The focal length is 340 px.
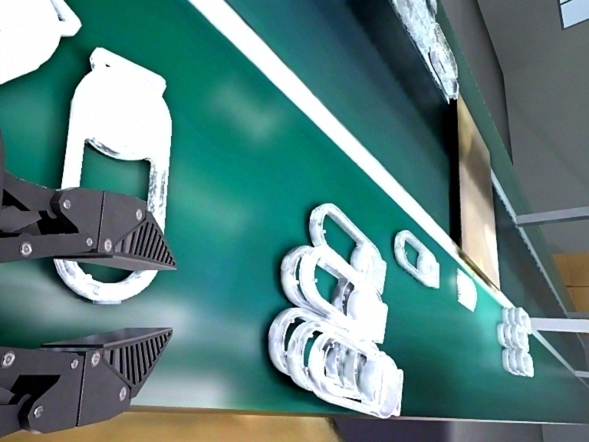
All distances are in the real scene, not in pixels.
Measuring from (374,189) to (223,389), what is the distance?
36.9cm

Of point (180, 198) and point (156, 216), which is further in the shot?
point (180, 198)

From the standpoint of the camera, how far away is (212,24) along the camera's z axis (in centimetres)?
32.9

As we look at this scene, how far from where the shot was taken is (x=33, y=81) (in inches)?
8.28

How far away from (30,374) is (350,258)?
389mm

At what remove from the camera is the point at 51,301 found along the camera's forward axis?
7.91 inches

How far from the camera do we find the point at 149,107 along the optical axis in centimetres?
26.4

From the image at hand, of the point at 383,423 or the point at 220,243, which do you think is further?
the point at 383,423

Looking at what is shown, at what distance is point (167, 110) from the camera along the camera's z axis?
10.22 inches

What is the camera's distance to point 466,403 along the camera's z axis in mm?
710

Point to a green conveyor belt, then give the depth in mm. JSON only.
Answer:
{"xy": [381, 115], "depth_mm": 604}

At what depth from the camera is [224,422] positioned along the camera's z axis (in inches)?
11.65

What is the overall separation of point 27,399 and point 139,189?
176mm

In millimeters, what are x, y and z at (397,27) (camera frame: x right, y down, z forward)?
(225, -422, 737)

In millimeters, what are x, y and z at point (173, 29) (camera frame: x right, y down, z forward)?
(-105, -167, 295)

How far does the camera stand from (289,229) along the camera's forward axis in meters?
0.37

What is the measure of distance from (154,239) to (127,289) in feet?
0.26

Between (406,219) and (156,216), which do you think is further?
(406,219)
